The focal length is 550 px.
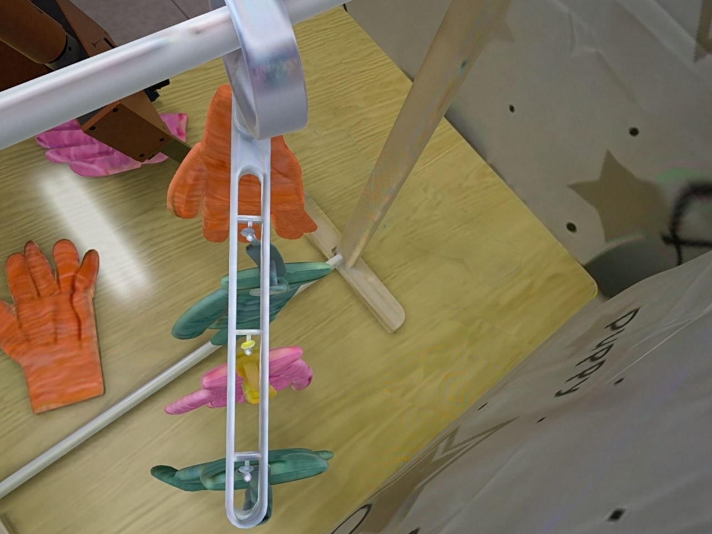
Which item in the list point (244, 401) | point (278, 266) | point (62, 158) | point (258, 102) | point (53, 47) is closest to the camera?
point (258, 102)

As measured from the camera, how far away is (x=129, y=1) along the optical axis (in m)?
1.712

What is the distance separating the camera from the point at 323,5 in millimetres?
196

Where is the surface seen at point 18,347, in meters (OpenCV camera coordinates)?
(-0.330, 0.079, 0.533)

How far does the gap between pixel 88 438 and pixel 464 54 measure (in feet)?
1.514

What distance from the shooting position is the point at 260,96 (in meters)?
0.181

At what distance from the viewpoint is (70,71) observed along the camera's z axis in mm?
156

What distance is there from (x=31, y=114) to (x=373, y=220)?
38.8 centimetres

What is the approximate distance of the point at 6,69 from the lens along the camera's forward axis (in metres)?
0.739

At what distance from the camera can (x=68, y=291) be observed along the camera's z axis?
0.567 metres

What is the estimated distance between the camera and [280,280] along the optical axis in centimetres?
30.9

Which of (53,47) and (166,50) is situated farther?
(53,47)

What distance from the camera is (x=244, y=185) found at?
1.344ft

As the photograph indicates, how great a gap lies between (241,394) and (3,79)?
0.638 meters

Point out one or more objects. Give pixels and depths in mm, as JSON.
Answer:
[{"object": "clothes rack", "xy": [390, 173], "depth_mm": 455}, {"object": "teal glove", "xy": [310, 466], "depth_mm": 316}, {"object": "orange glove", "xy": [46, 355], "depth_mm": 533}, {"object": "white plastic hanger", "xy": [270, 74], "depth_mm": 179}]

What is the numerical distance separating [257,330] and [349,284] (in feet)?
1.277

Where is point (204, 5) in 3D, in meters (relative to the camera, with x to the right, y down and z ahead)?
(-0.491, -0.846, 1.767)

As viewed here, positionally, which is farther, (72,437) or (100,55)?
(72,437)
